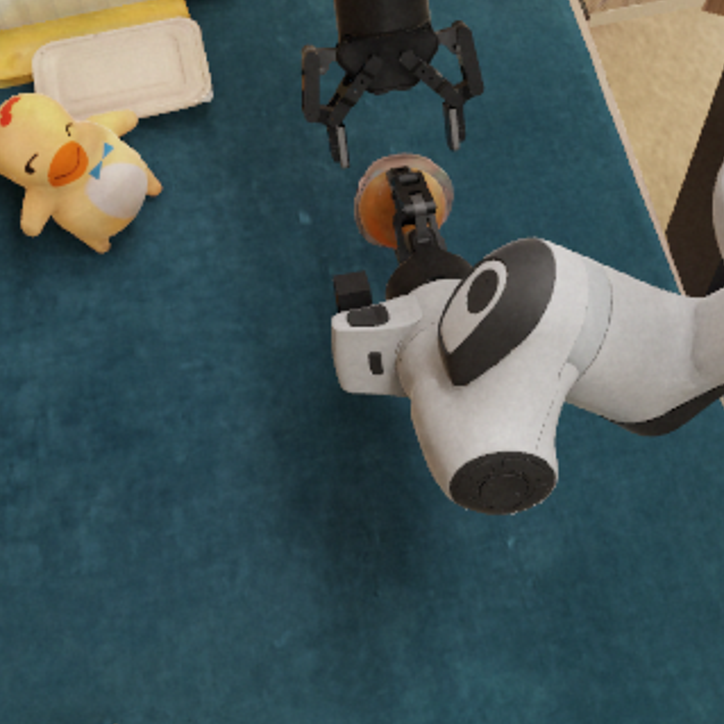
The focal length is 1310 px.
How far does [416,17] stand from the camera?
3.277 ft

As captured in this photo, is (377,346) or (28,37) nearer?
(377,346)

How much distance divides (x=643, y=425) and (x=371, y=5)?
1.216 feet

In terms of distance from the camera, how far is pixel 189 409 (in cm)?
126.0

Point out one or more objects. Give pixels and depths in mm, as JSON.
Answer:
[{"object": "yellow plush toy", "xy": [78, 173], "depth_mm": 1257}]

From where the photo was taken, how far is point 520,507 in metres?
0.891

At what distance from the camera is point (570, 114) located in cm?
139.8

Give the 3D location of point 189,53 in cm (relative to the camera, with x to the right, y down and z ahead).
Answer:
(-18.9, -33.9, 140.2)

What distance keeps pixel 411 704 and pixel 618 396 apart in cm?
39.4

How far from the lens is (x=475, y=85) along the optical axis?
3.449 feet

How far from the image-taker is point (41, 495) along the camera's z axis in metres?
1.226

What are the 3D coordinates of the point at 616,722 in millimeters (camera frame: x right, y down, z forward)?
(207, 292, 1141)

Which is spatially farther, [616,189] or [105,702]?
[616,189]

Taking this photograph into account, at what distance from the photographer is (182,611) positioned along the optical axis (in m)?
1.181

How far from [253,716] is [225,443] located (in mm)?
243

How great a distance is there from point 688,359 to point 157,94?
0.722 m

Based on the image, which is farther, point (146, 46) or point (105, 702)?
point (146, 46)

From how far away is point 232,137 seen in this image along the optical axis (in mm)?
1392
